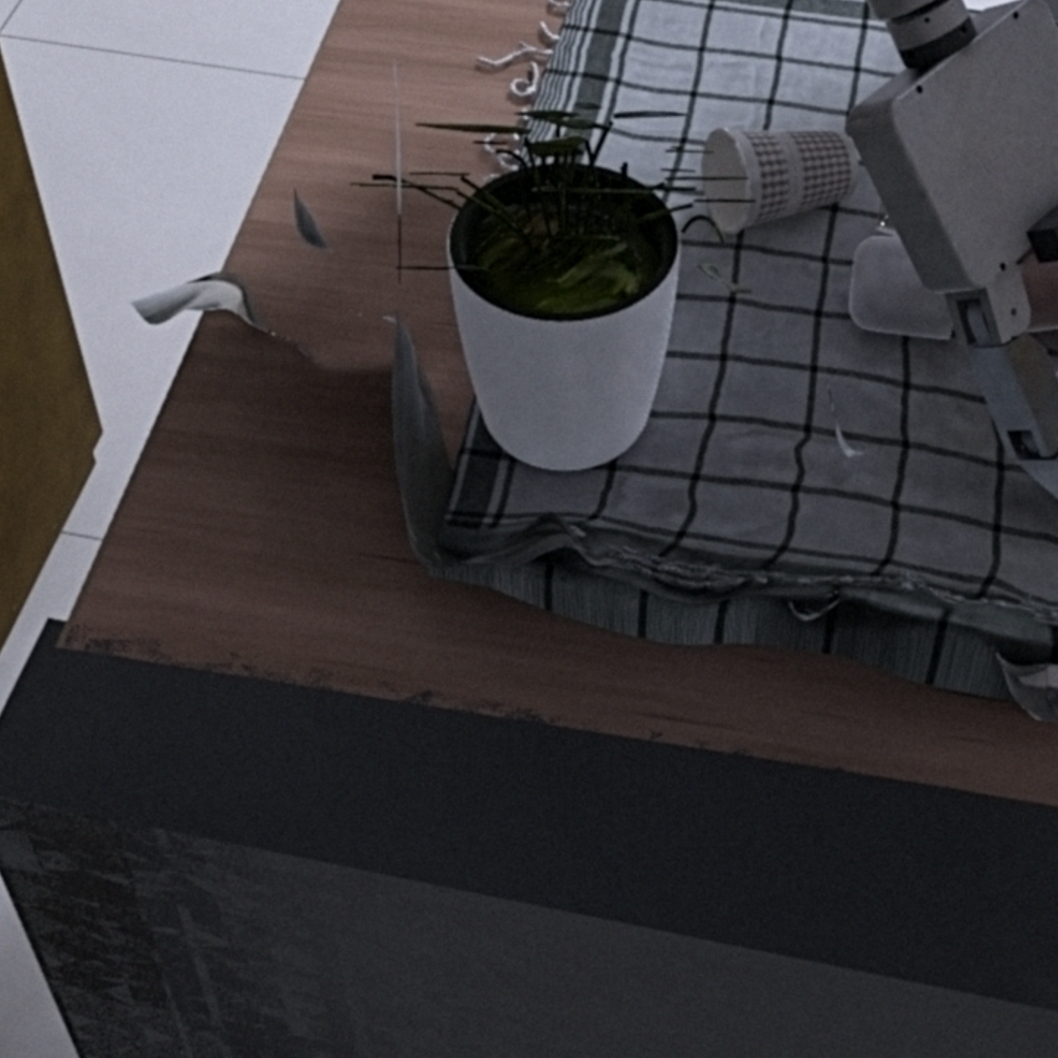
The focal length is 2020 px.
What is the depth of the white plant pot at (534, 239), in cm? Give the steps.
Physical size: about 19.7 cm
Edges: (476, 395), (611, 121)
Apparent size = sqrt((611 - 476)^2 + (395 - 121)^2) = 305 px
Distance from the camera = focal length * physical size / apparent size = 2020 * 19.7 / 305 = 130.5 cm
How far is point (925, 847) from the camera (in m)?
1.12
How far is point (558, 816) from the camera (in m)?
1.14
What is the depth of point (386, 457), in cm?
131.7
